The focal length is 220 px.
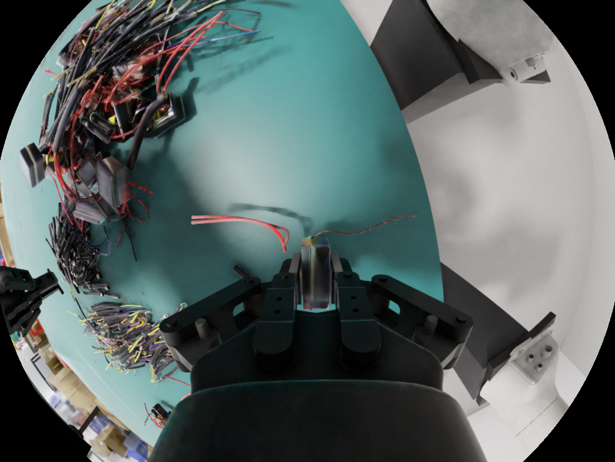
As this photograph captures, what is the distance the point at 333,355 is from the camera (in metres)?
0.060

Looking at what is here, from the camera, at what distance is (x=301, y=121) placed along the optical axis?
168 millimetres

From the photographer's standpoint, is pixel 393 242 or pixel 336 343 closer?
pixel 336 343

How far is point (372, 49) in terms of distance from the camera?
0.284 metres

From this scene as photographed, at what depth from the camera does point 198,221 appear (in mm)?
150

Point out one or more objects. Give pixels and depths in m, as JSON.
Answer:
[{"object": "grey box", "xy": [114, 180], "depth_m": 0.122}, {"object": "grey module", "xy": [318, 284], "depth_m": 0.136}]

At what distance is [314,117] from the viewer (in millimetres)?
167

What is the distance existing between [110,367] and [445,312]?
23.69 inches

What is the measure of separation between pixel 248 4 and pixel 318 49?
0.337 feet

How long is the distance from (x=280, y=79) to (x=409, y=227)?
0.179 metres

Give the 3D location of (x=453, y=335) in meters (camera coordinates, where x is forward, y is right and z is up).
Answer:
(0.065, 0.057, -0.041)

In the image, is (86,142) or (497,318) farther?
(497,318)

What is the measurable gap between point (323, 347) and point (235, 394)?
0.150 feet

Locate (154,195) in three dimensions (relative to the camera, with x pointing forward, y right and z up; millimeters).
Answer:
(184, -158, 37)

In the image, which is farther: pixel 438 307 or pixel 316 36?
pixel 316 36

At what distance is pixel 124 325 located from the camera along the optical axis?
21.8 centimetres

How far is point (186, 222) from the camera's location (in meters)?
0.190

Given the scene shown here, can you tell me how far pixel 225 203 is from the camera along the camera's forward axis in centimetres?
18.6
